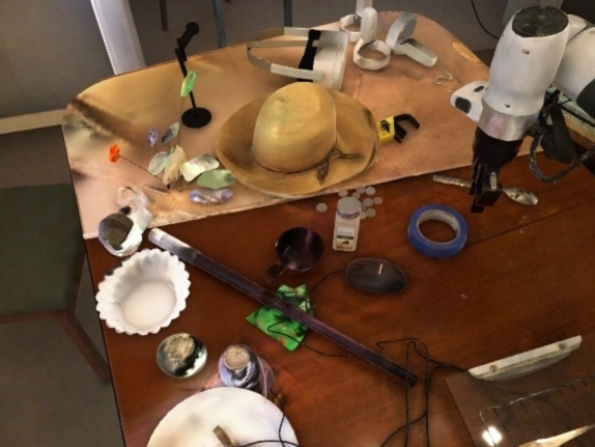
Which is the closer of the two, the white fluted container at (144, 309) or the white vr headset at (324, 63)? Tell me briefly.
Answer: Should be the white fluted container.
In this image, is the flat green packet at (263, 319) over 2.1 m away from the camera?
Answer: No
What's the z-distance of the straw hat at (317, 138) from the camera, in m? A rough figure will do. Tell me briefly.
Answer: 1.08 m.
